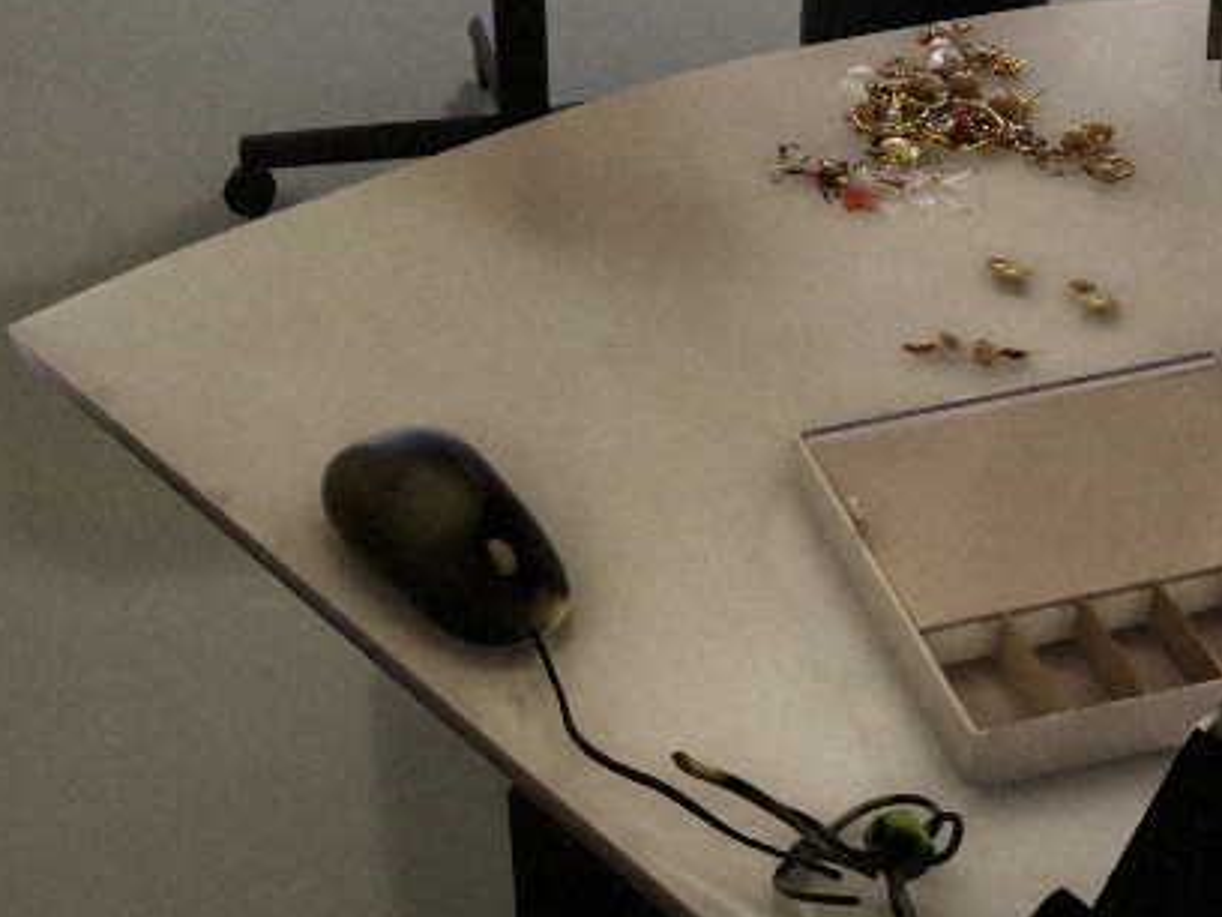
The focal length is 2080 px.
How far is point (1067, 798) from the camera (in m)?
0.623
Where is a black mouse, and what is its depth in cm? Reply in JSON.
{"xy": [402, 477], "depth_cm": 70.3}
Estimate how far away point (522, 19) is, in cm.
206.8
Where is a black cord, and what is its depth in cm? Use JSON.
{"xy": [888, 852], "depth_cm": 58.0}
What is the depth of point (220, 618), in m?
1.811
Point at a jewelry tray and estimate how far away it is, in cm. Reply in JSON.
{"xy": [1133, 693], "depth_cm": 63.0}
